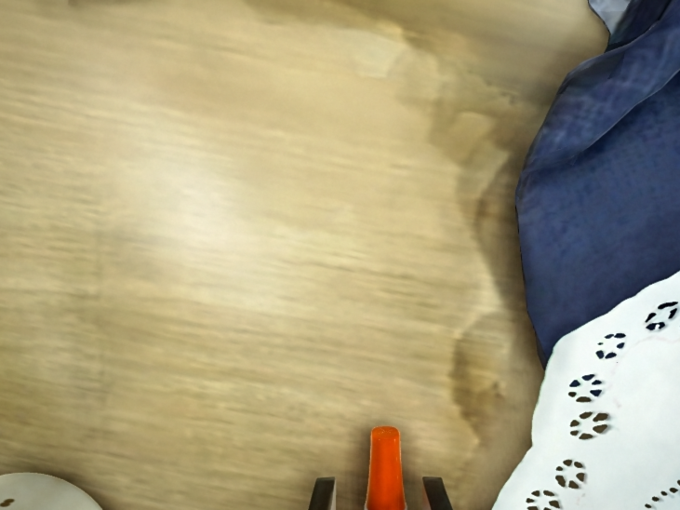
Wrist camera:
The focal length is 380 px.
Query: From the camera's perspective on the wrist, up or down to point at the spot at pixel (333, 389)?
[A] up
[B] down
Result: A
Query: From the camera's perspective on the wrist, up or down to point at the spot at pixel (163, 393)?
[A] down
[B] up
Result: B
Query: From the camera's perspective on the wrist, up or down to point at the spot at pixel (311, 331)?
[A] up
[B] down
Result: A
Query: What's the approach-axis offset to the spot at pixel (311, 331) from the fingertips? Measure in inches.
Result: 0.2 inches
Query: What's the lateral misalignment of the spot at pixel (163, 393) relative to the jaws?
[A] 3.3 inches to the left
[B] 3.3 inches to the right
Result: A
